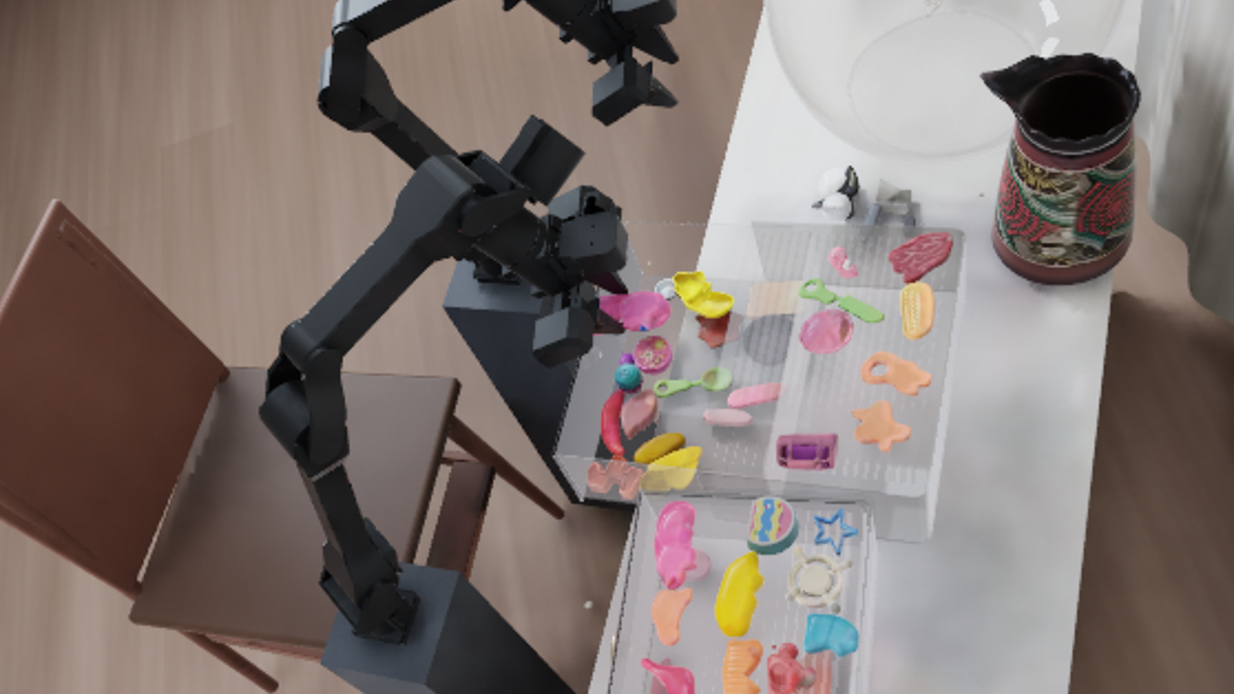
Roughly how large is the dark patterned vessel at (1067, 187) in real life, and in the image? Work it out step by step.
Physical size ≈ 25.6 cm
Opposite edges: (1058, 55), (1074, 284)
Size in pixels = √((1074 - 1058)² + (284 - 55)²) = 230 px
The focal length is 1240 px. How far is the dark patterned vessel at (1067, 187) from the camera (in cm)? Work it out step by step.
Distance = focal length × physical size / size in pixels = 1240 × 25.6 / 230 = 138.0 cm
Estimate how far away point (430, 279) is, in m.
2.53
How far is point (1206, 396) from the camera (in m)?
1.97
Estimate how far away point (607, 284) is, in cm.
127.2
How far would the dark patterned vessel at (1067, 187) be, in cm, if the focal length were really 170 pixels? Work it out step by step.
Distance = focal length × physical size / size in pixels = 170 × 25.6 / 230 = 18.9 cm
